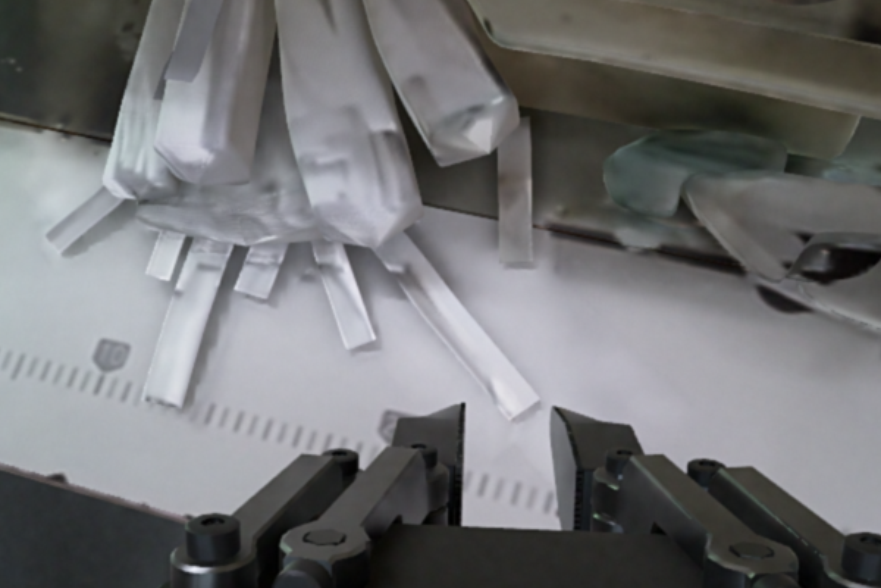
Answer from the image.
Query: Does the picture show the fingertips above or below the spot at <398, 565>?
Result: above
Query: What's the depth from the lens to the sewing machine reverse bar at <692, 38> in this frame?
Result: 0.249 meters
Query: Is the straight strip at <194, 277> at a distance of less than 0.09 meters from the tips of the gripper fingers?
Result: nope
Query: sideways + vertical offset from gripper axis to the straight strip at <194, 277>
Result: left: 0.099 meters and up: 0.015 meters
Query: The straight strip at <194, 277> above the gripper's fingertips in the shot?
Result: yep
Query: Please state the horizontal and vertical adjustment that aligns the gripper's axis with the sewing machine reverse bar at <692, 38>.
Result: right: 0.045 meters and up: 0.086 meters
